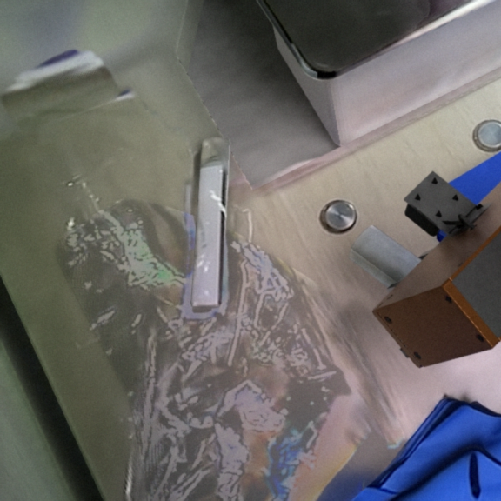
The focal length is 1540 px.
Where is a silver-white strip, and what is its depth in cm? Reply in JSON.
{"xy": [208, 254], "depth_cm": 104.1}
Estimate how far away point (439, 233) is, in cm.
104.7
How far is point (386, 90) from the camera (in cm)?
107.9
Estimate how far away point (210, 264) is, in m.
1.038
